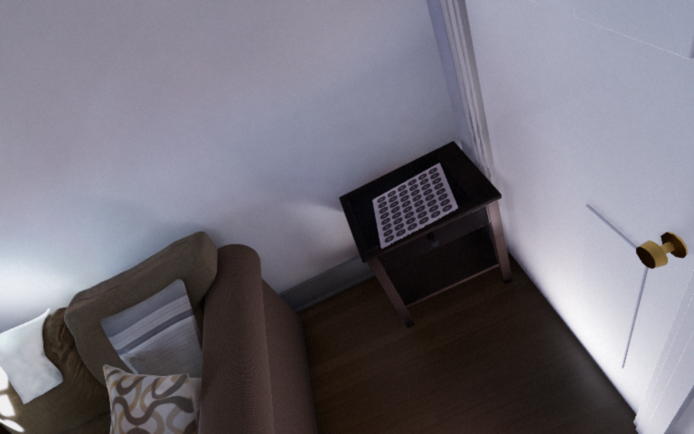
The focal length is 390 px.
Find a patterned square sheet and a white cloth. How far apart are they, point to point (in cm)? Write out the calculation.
Patterned square sheet: pixel (400, 217), depth: about 150.7 cm
White cloth: pixel (25, 372), depth: about 154.0 cm
Difference across the image: about 161.3 cm
Depth difference = 154.0 - 150.7 = 3.3 cm
Straight-line distance = sqrt(difference across the image^2 + depth difference^2) = sqrt(161.3^2 + 3.3^2) = 161.3 cm
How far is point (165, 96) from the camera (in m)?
1.330
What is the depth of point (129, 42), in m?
1.203
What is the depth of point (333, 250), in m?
2.010
